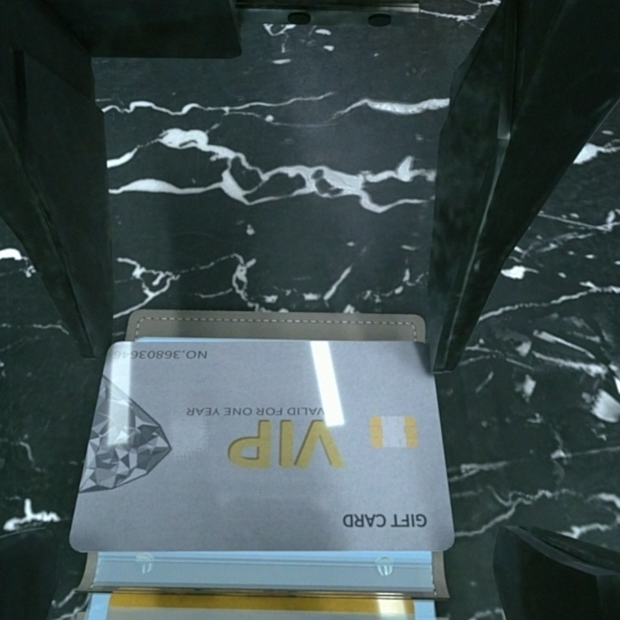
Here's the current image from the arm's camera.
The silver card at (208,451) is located 33 mm from the end effector's fingertips.
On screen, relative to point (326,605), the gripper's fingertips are higher.
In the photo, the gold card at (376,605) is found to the right of the gripper.
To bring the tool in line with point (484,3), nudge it right.
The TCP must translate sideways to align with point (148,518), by 32 mm to the left.
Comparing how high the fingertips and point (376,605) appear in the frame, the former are higher.
